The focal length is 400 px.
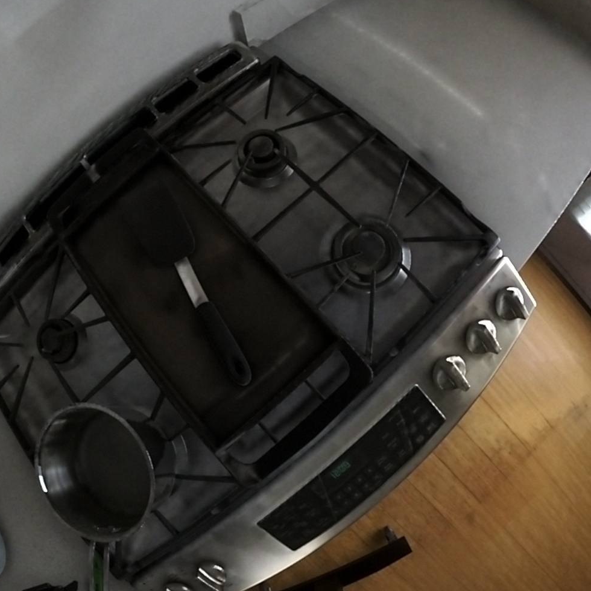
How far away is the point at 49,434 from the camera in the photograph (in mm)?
421

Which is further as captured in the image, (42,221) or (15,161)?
(42,221)

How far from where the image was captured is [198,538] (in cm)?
48.2

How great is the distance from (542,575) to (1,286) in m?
2.068

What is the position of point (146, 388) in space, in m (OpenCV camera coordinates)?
(-0.232, 0.148, 0.590)

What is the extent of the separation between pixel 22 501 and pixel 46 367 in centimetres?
25.6

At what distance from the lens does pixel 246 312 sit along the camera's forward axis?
1.696 ft

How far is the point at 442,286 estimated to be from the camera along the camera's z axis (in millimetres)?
573

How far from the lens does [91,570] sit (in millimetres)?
372

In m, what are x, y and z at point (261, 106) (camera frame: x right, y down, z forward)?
(-0.059, -0.345, 0.676)

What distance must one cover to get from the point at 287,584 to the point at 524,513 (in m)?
0.965

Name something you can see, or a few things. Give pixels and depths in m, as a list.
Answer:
- dark griddle (232, 281): 0.527 m
- steel saucepan (92, 442): 0.498 m
- black spatula (172, 239): 0.523 m
- range burner cap (372, 252): 0.569 m

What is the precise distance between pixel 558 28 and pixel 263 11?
0.719 meters

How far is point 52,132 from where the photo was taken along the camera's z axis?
1.747 ft

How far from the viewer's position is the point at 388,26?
68.8 cm

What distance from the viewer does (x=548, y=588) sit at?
3.831ft

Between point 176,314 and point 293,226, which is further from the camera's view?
point 293,226
